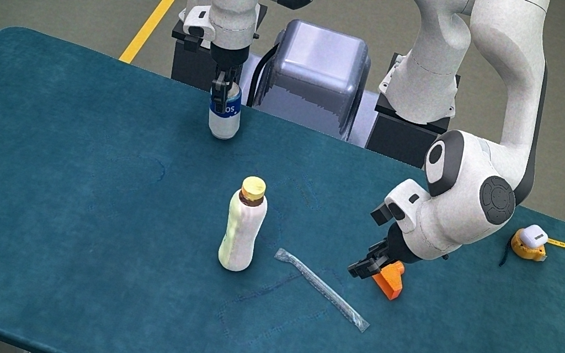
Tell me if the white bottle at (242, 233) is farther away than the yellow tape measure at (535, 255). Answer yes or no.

no

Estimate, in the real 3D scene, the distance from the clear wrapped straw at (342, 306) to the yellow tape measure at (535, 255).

0.45 meters

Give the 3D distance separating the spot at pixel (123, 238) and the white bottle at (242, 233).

0.25 meters

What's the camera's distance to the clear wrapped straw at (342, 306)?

1.60 meters

